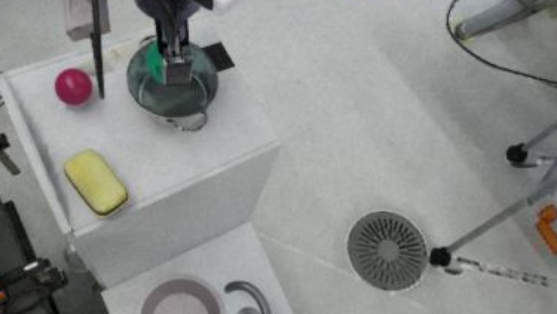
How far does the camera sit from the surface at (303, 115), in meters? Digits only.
1.79
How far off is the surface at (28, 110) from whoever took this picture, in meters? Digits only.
0.73
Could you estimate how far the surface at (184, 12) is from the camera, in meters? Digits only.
0.56
